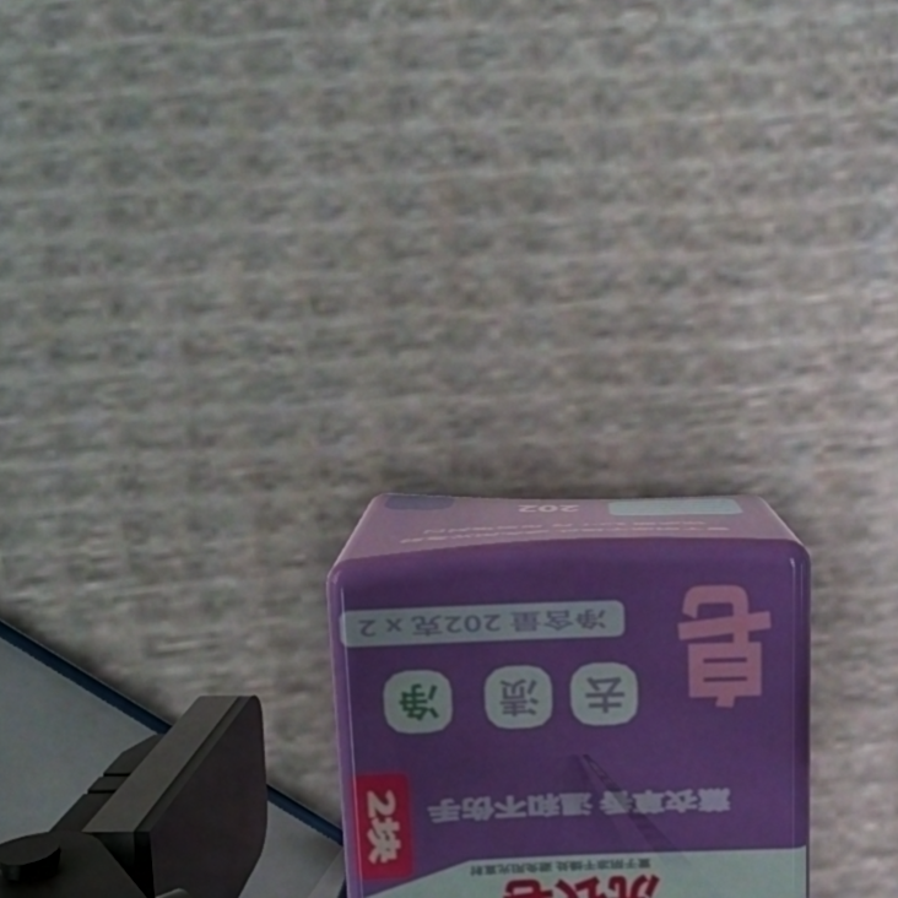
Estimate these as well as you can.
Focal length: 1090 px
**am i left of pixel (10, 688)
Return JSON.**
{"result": false}

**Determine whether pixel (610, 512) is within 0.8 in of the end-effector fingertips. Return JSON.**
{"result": false}

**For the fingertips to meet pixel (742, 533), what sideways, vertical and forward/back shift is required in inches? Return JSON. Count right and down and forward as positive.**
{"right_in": 0.9, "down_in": -1.1, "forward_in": 0.4}

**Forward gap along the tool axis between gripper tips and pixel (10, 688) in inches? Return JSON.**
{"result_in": 1.6}

